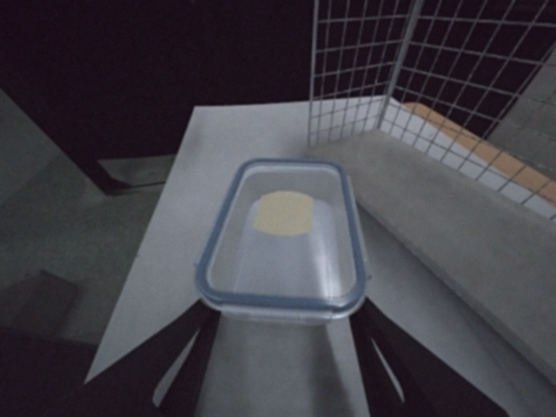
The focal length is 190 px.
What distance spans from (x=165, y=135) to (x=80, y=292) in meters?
0.920

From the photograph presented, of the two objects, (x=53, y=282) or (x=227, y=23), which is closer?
(x=53, y=282)

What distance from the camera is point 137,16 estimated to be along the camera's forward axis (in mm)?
863

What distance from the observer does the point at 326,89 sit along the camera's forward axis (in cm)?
107.1

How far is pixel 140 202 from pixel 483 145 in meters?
1.510

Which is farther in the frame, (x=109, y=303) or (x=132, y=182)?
(x=132, y=182)

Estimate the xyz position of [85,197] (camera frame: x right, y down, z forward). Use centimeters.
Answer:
(-116.0, -6.6, 130.6)

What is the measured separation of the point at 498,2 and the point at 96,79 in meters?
1.813

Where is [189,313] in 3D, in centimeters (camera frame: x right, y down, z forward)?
(-4.1, 5.1, 9.8)

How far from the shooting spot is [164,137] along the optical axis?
1.232m

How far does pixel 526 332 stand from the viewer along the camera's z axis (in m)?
0.121

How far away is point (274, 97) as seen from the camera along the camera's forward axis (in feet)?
3.668

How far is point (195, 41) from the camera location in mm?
936

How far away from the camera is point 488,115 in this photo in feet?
2.782

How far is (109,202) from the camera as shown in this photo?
125.7 centimetres

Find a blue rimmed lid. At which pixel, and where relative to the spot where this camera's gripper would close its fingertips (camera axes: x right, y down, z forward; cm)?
[276, 226], offset (-0.5, -4.2, -0.9)

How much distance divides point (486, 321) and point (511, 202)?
15.4 cm

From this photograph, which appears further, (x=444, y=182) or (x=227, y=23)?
(x=227, y=23)
